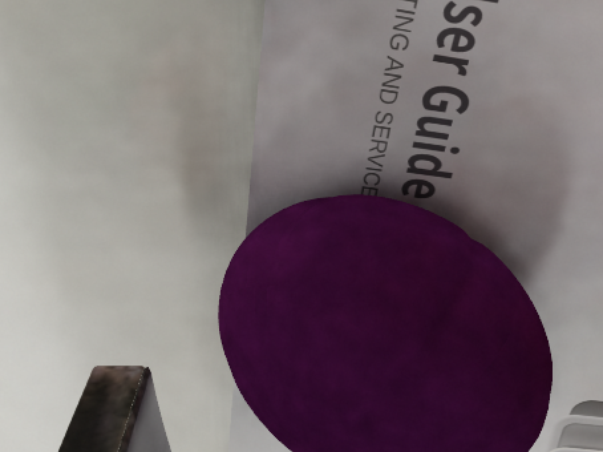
Q1. how far the spot at pixel (257, 107) from gripper fingers
A1. About 4.2 cm straight-line.

Q2. How much does the wrist need to advance for the fingertips to be even with the spot at pixel (566, 298)?
A2. Close to 2.4 cm.

Q3. Where's the spot at pixel (566, 298) relative to the claw, left or right?
A3. Right.

